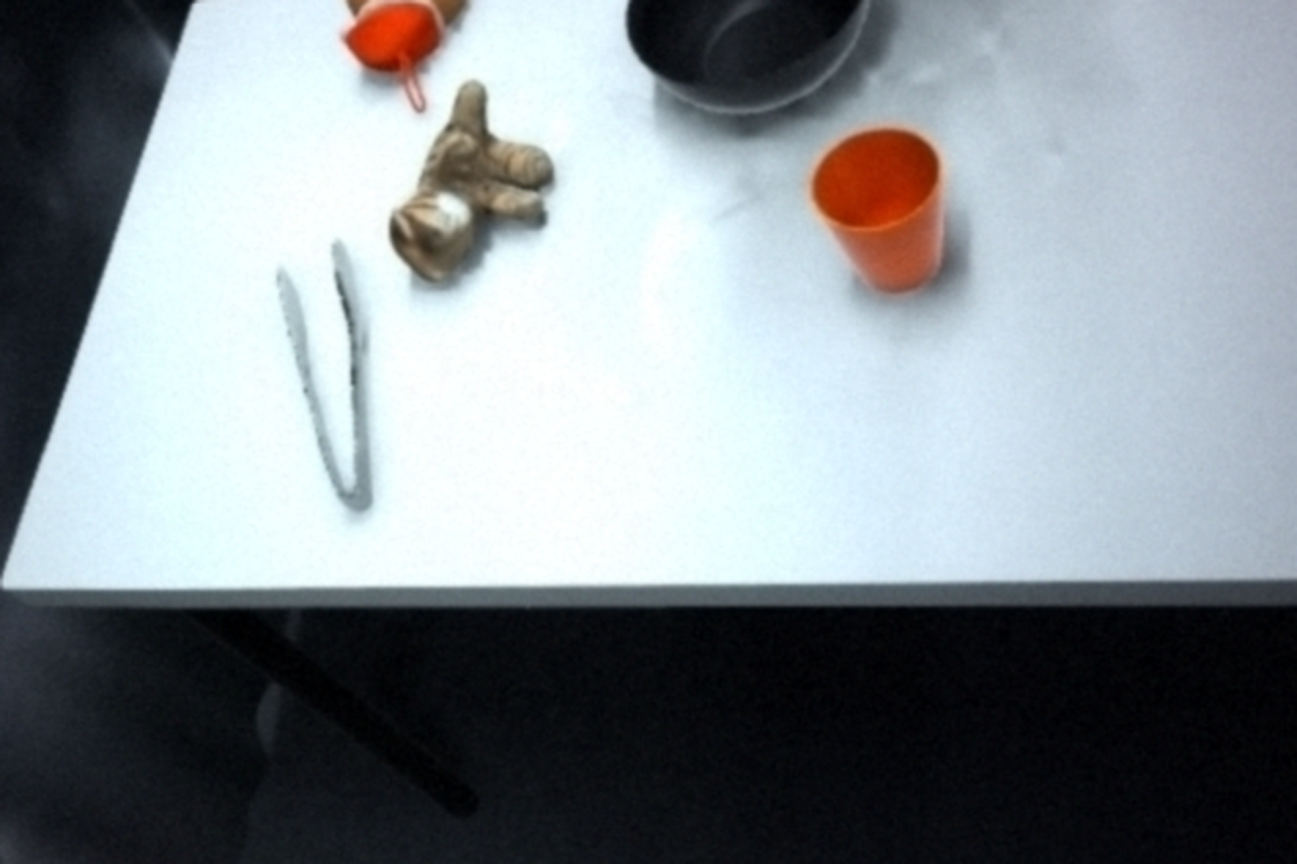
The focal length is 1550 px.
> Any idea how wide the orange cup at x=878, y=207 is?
2.9 inches.
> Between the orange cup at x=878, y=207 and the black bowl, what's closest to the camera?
The orange cup.
